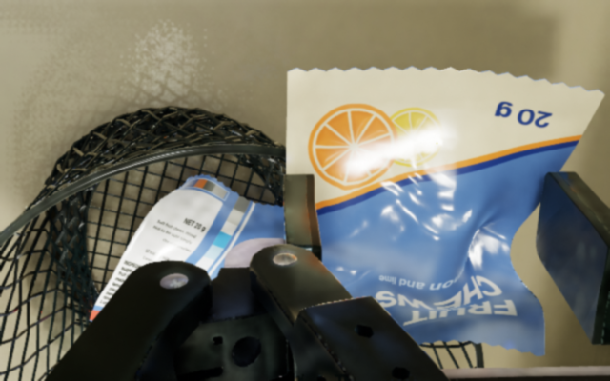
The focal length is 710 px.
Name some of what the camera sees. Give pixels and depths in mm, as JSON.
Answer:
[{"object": "black mesh basket", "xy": [94, 169], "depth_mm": 213}]

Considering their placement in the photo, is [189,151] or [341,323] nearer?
[341,323]

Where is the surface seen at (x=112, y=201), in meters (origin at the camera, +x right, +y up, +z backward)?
(-0.083, -0.005, -0.306)

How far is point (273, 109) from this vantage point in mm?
307

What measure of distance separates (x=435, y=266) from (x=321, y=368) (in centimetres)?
7.4

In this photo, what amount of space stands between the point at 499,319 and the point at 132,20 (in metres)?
0.181

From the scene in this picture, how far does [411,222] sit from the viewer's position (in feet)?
0.523

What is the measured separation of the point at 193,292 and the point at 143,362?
0.72 inches

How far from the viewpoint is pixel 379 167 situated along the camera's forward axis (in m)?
0.159

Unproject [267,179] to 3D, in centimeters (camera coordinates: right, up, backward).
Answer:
(-1.7, 0.5, -31.7)

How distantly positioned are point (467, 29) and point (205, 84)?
0.119 m

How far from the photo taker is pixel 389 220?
0.524 ft

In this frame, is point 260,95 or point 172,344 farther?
point 260,95

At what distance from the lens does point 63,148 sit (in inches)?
11.48

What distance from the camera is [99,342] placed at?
10.0 cm

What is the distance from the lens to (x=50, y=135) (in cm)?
28.8

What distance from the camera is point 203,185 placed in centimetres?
30.7

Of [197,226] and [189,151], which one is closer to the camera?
[189,151]
